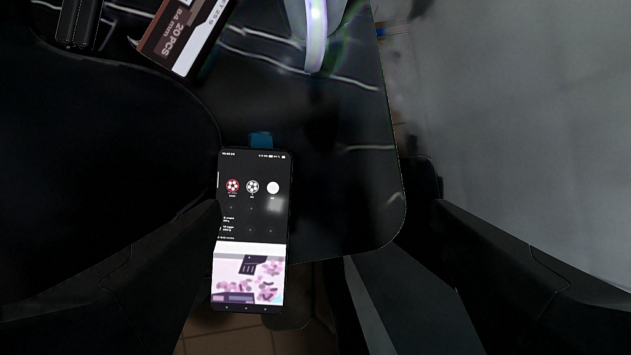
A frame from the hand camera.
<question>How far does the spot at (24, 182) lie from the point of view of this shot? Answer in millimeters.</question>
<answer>234 millimetres</answer>
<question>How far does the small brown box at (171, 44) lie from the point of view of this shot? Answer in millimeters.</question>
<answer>246 millimetres</answer>
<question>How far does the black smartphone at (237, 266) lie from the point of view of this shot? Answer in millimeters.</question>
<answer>253 millimetres</answer>
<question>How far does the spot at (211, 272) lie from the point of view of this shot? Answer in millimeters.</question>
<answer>262 millimetres</answer>
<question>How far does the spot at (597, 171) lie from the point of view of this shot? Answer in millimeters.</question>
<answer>387 millimetres</answer>
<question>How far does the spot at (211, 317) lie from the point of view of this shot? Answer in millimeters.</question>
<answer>902 millimetres</answer>
